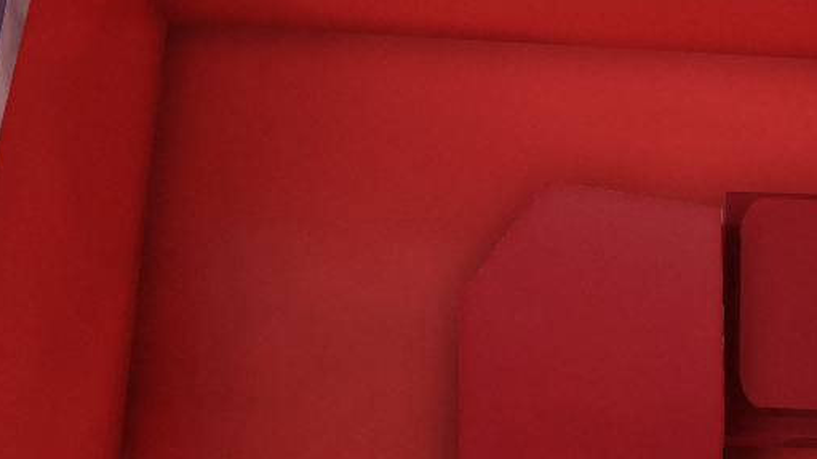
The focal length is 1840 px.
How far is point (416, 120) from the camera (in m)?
0.235
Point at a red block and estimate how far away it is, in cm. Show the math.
Position in the image: (561, 431)
Edges: (460, 417), (724, 417)
Apparent size = 724 - 460 = 264 px
True size: about 3.0 cm
Depth = focal length * true size / apparent size = 1840 * 3.0 / 264 = 20.9 cm
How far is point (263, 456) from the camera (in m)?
0.226
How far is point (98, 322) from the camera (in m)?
0.215
